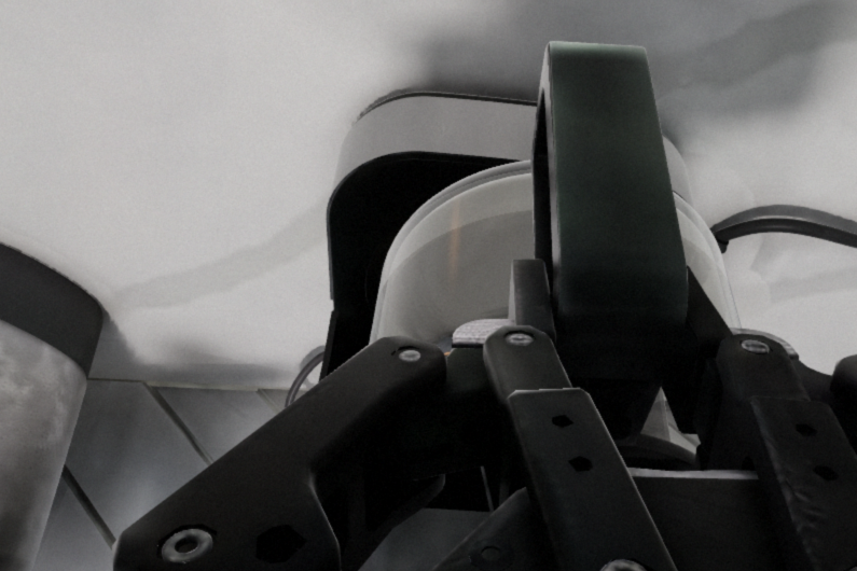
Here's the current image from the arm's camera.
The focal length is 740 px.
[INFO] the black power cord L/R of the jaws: Right.
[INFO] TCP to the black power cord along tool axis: 14 cm.
